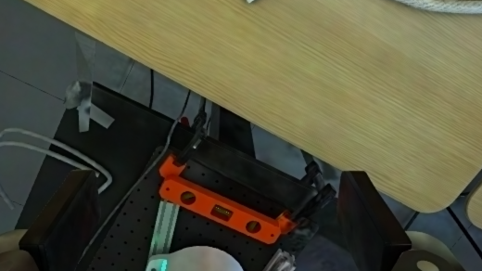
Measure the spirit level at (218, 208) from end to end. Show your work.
Physical span ≈ 20.3 cm
Edge pixels: (162, 183), (279, 235)
Span in pixels = √((279 - 162)² + (235 - 183)²) = 128 px
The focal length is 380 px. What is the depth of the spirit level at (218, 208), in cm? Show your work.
Depth = focal length · physical span / span in pixels = 380 · 20.3 / 128 = 60.3 cm
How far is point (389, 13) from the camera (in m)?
0.565
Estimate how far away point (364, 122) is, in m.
0.616
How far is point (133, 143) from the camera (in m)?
0.596
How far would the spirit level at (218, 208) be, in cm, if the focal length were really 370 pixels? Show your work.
Depth = focal length · physical span / span in pixels = 370 · 20.3 / 128 = 58.7 cm
